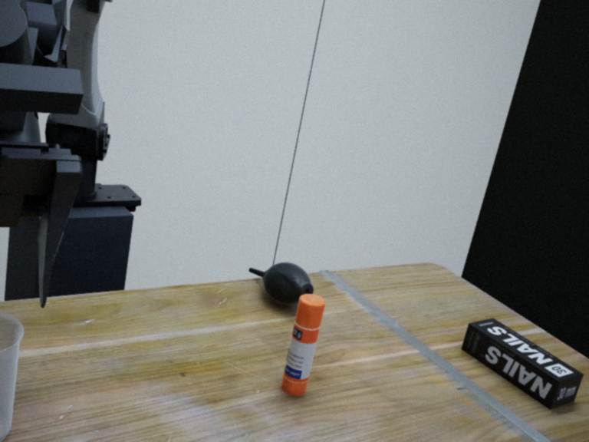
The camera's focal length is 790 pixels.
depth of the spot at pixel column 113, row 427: 0.706 m.
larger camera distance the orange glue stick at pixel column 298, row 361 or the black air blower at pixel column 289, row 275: The black air blower.
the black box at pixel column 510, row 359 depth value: 0.918 m.
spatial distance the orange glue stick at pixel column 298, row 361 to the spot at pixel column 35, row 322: 0.287 m.
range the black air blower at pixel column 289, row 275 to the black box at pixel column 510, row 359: 0.277 m.
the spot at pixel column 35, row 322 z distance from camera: 0.847 m.
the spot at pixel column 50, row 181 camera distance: 0.648 m.
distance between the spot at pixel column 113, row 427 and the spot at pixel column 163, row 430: 0.044 m.
